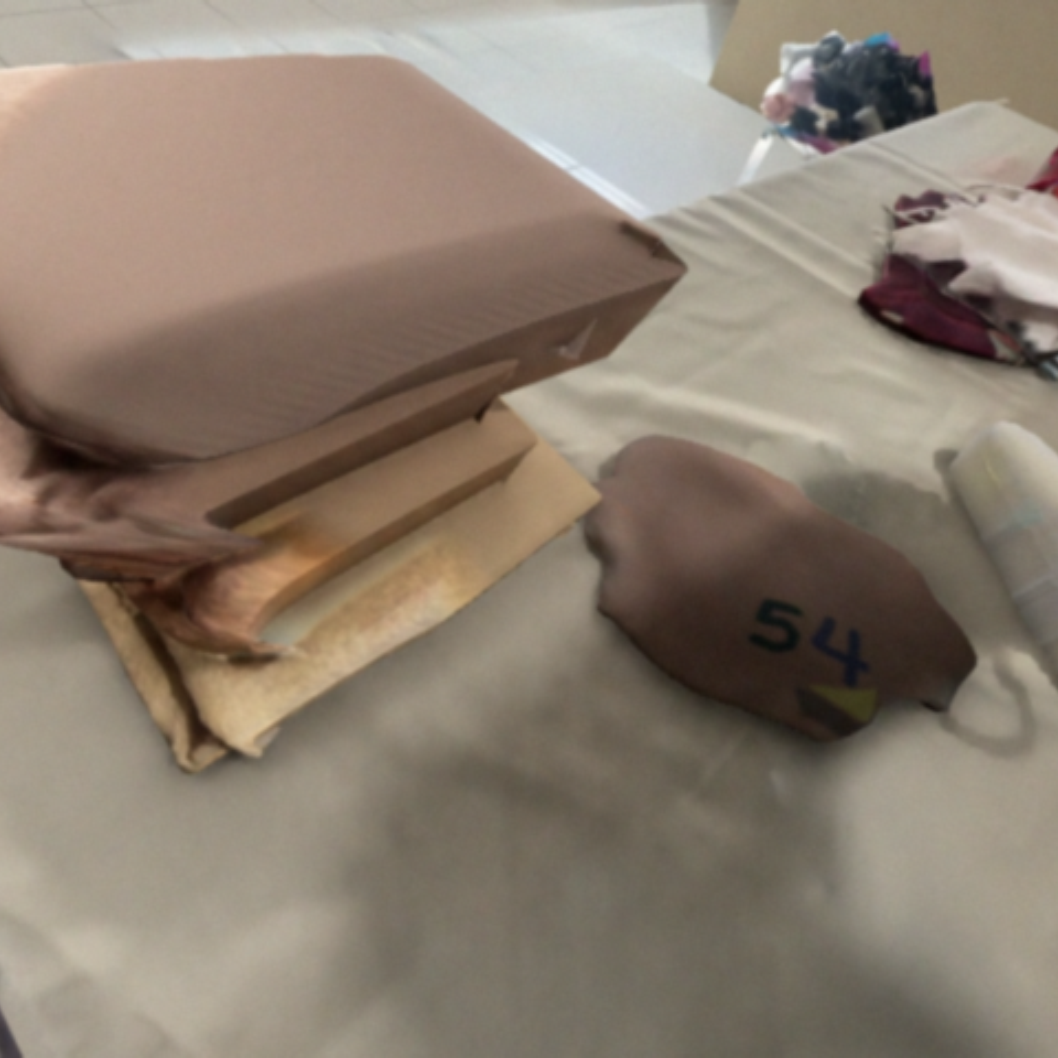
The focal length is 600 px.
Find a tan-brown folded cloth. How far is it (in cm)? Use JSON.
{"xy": [303, 543], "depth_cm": 24.0}
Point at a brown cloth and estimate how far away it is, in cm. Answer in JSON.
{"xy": [792, 646], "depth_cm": 33.7}
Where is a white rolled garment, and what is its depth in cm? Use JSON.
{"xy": [1026, 501], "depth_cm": 41.0}
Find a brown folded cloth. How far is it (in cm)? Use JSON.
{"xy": [197, 501], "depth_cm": 20.1}
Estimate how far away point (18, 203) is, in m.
0.17
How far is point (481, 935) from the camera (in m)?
0.27
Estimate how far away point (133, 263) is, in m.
0.17
